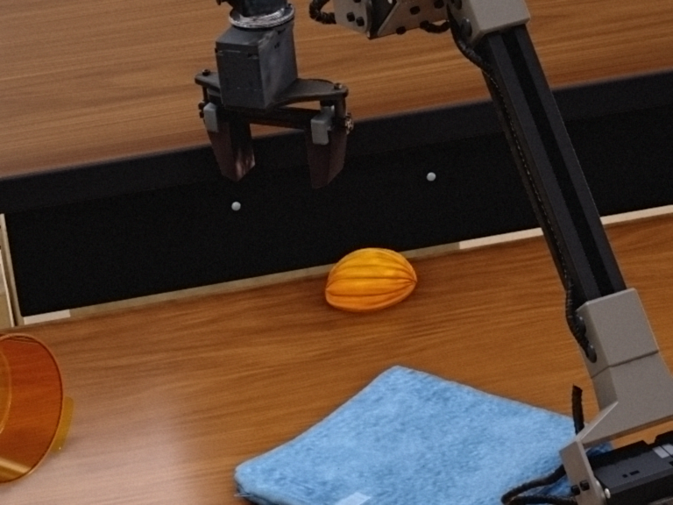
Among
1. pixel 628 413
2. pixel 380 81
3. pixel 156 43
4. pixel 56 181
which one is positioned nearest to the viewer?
pixel 628 413

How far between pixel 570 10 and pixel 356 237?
0.725ft

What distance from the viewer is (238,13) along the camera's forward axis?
125.5cm

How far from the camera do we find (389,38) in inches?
57.73

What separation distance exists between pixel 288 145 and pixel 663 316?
25.4cm

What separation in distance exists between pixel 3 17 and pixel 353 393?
47.2 centimetres

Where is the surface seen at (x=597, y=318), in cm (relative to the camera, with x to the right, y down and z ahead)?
(11.0, 2.8, 90.7)

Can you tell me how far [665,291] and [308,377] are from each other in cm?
23.5

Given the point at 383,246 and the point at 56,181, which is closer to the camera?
the point at 56,181

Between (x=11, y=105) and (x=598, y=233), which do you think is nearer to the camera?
(x=598, y=233)

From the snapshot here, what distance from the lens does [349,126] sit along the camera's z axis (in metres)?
1.265

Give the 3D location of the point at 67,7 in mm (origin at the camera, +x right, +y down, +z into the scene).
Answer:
(-196, -179, 1572)

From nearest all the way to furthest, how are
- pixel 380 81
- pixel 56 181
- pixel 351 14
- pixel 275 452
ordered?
pixel 351 14, pixel 275 452, pixel 56 181, pixel 380 81

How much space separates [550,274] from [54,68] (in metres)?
0.369

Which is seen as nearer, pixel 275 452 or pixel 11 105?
pixel 275 452

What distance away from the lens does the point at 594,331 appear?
2.975 feet

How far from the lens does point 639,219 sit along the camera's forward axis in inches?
56.34

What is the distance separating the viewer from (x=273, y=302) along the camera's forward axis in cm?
136.5

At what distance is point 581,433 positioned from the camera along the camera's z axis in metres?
0.904

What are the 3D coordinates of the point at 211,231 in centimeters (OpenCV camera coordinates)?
(-8.2, -1.4, 141.3)

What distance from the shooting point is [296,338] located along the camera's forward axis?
1320mm

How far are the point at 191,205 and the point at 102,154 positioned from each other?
0.314 ft

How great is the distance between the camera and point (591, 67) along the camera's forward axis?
4.568ft
